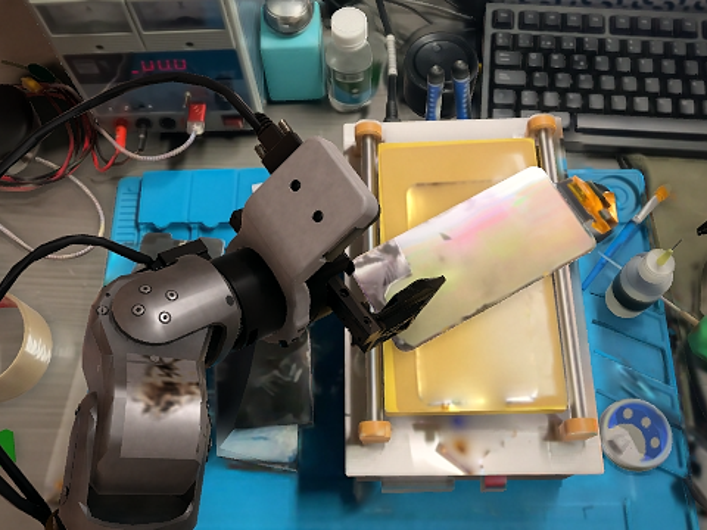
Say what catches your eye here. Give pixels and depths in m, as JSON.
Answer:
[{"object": "display panel", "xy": [472, 259], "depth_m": 0.500}, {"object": "white squeeze bottle", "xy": [623, 304], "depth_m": 0.577}, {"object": "beige tape roll", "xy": [8, 383], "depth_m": 0.573}]

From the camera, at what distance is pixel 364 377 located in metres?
0.502

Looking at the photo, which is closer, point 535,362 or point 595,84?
point 535,362

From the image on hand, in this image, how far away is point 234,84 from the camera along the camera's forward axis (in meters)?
0.616

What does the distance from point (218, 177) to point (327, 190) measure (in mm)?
327

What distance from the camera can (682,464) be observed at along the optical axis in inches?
22.14

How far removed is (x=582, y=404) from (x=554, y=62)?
34.1 centimetres

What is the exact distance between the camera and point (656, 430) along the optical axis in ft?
1.854

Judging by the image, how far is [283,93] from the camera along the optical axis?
683 mm

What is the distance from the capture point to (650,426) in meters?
0.566

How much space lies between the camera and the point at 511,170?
0.526 metres

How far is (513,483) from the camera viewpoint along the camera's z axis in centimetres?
56.1

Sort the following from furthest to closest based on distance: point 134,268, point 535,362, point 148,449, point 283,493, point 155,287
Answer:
point 134,268
point 283,493
point 535,362
point 155,287
point 148,449

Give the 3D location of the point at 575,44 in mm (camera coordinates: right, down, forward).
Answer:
(200, -198, 677)

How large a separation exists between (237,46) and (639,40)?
363mm

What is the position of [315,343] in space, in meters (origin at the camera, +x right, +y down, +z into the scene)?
(-0.030, 0.064, 0.606)

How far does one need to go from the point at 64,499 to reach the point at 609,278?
458 millimetres

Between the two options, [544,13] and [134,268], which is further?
[544,13]
